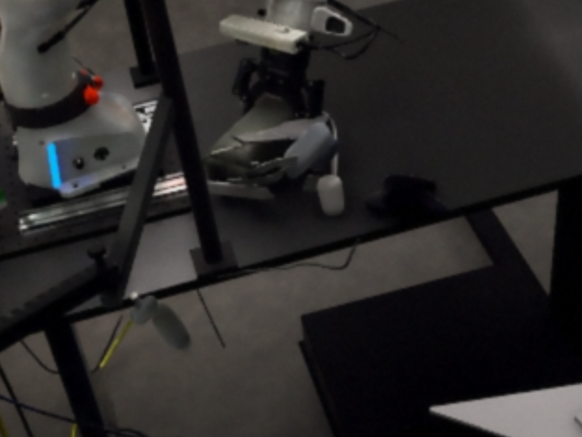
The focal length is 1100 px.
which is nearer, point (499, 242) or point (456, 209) point (456, 209)
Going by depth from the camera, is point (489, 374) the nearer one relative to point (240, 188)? no
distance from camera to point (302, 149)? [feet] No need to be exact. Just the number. 5
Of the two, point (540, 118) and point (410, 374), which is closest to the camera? point (540, 118)
